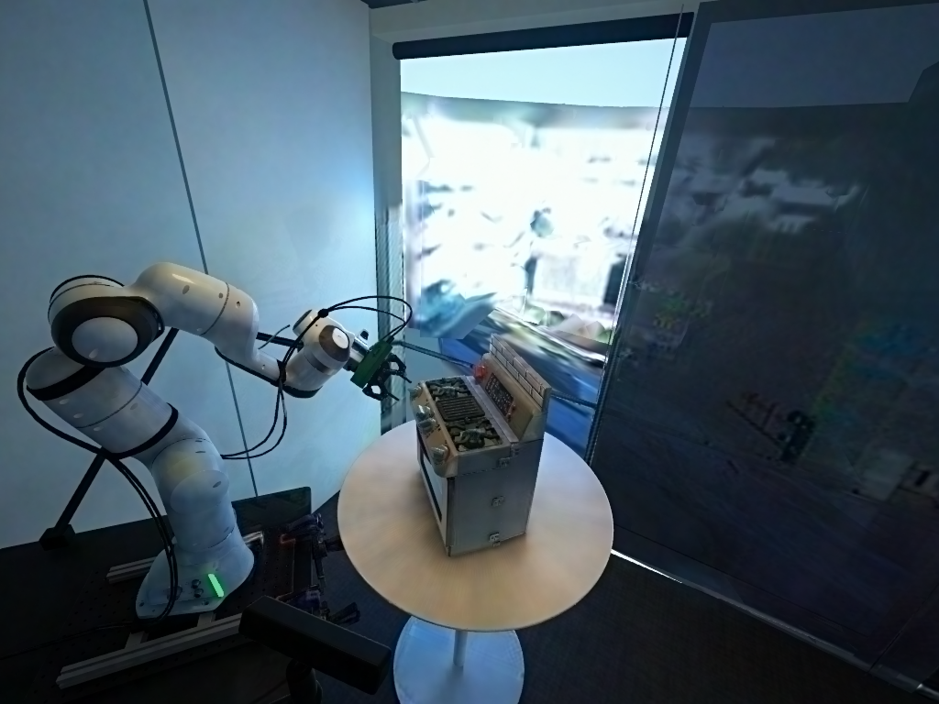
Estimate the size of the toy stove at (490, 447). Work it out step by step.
Actual size ≈ 50.1 cm
Edge pixels: (472, 375), (512, 536)
Size in pixels = sqrt((512 - 472)^2 + (536 - 375)^2) = 166 px
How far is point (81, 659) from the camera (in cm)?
77.3
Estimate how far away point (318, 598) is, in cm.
88.0
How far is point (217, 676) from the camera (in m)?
0.771
